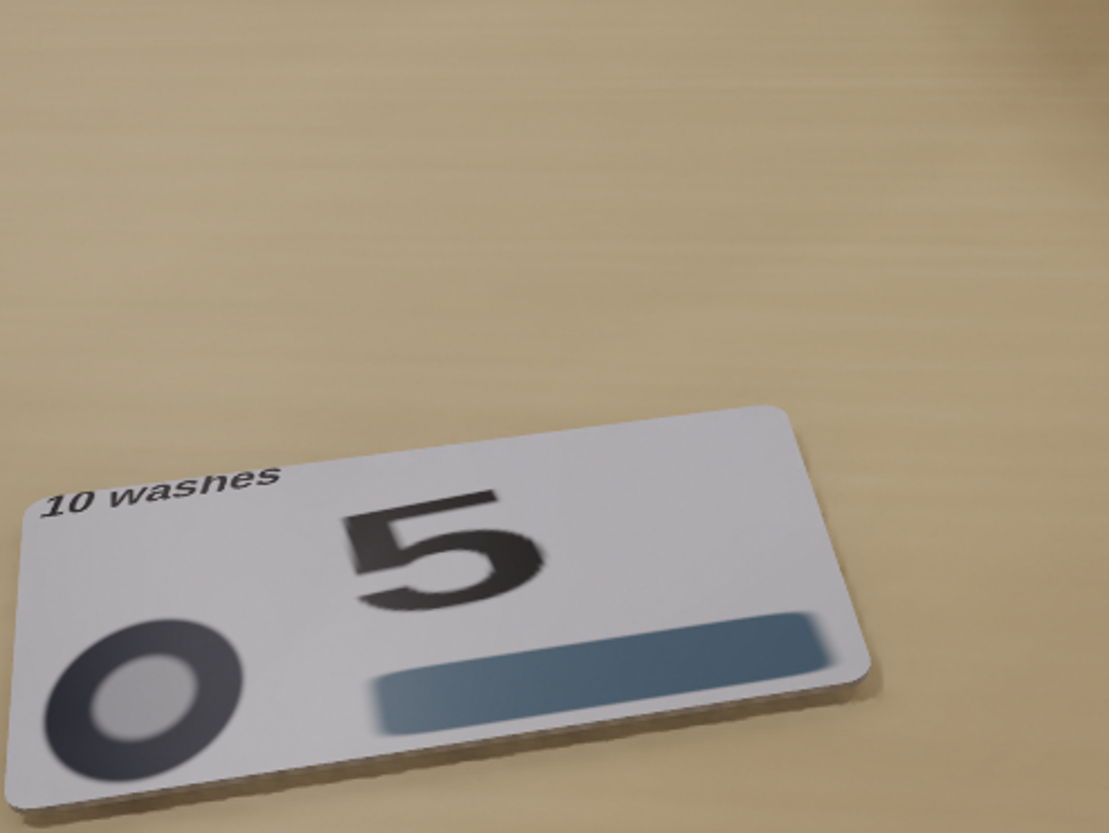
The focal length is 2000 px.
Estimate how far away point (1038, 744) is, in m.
0.18
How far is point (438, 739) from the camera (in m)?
0.19
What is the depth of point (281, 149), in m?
0.30
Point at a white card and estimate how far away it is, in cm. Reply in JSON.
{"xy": [683, 598], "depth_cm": 20.2}
